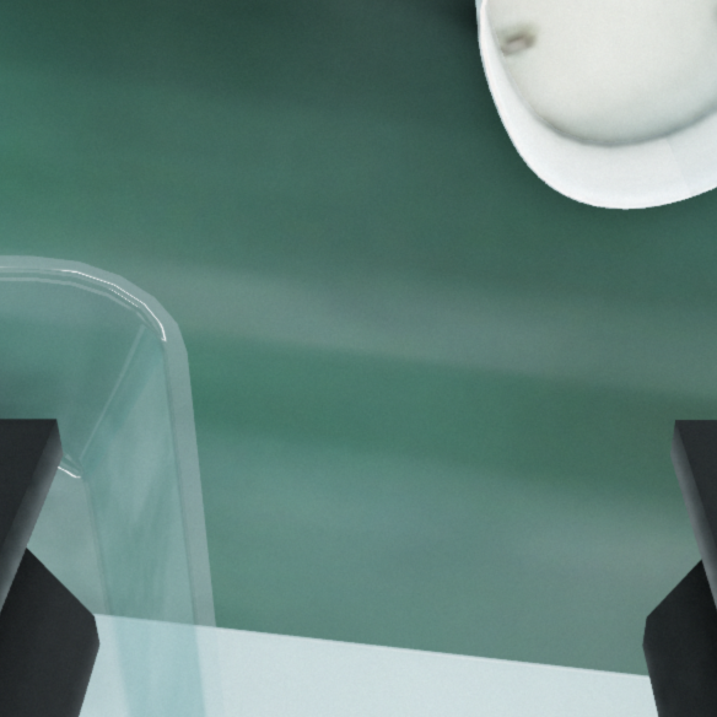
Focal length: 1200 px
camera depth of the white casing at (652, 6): 11.1 centimetres
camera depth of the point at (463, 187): 14.7 centimetres
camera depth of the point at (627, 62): 11.4 centimetres
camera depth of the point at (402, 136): 14.4 centimetres
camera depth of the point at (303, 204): 14.9 centimetres
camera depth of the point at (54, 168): 14.8 centimetres
